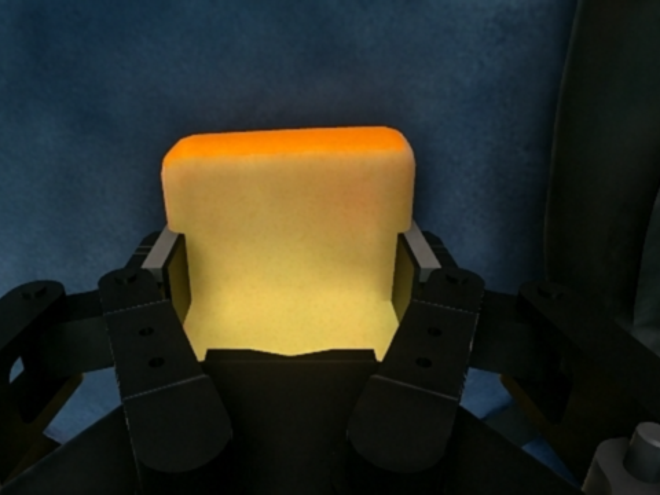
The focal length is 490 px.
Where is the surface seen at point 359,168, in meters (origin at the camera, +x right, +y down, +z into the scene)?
(0.007, -0.021, 0.129)

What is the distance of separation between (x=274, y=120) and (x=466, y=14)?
6.1cm

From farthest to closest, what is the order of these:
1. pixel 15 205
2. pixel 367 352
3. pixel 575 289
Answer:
1. pixel 15 205
2. pixel 575 289
3. pixel 367 352

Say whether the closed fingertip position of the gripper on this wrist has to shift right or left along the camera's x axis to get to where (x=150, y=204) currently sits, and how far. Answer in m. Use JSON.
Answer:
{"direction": "left", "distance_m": 0.046}

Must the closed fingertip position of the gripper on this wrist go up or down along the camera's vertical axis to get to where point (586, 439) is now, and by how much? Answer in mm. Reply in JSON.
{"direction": "down", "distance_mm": 35}

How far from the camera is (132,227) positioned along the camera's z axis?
0.518ft

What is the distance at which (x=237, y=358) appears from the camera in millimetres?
88

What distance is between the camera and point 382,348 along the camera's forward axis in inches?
6.08

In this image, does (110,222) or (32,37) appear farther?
(110,222)

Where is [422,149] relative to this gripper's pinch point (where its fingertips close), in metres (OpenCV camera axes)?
(0.041, -0.030, 0.001)

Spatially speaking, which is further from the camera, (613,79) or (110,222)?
(110,222)

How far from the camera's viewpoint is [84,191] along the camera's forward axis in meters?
0.15

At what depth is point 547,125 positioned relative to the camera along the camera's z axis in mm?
154

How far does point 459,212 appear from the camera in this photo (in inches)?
6.47

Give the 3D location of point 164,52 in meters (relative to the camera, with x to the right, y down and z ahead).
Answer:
(-0.047, -0.055, 0.136)

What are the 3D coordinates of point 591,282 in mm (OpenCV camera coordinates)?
(64, 9, 126)

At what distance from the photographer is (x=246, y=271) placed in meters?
0.14

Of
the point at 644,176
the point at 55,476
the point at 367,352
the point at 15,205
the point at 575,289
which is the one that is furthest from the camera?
the point at 15,205

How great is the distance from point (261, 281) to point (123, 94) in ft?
0.23

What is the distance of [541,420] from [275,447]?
6.2cm

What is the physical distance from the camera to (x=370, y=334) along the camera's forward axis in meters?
0.15

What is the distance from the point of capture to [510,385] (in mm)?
115

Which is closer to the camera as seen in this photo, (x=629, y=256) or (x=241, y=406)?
(x=241, y=406)

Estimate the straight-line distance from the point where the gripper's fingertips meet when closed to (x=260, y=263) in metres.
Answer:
0.02

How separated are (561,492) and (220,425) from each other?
4.4cm

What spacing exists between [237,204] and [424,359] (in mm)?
71
